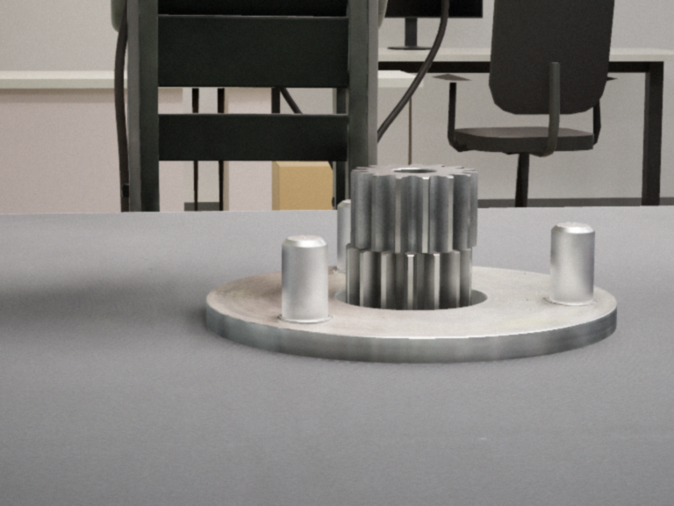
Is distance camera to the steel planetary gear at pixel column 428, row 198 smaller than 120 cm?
Yes.
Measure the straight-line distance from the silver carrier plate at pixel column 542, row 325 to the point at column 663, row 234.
26.7 cm.
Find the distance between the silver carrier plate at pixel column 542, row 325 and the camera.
52.1 cm.
